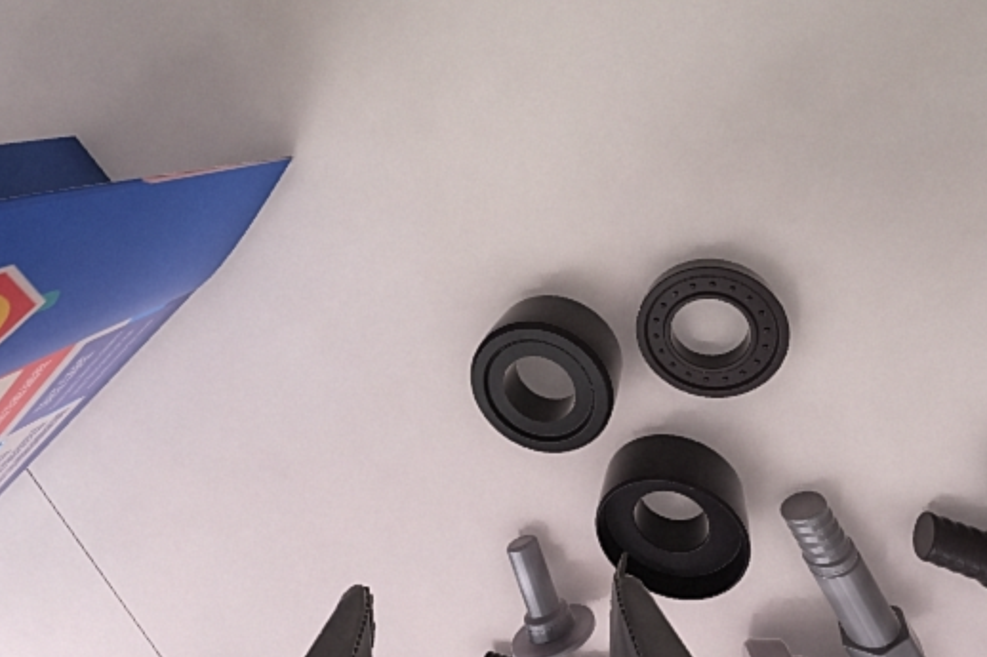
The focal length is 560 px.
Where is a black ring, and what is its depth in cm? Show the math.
Location: (749, 355)
Edge pixels: (713, 258), (713, 398)
Apparent size = 398 - 258 = 140 px
True size: about 4.2 cm
Distance = focal length * true size / apparent size = 560 * 4.2 / 140 = 16.8 cm
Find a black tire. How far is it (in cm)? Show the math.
Location: (705, 478)
Edge pixels: (672, 434), (672, 599)
Apparent size = 599 - 434 = 165 px
True size: about 5.0 cm
Distance = focal length * true size / apparent size = 560 * 5.0 / 165 = 17.0 cm
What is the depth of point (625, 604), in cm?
8.1
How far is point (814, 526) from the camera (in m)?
0.161
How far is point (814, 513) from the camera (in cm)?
16.1
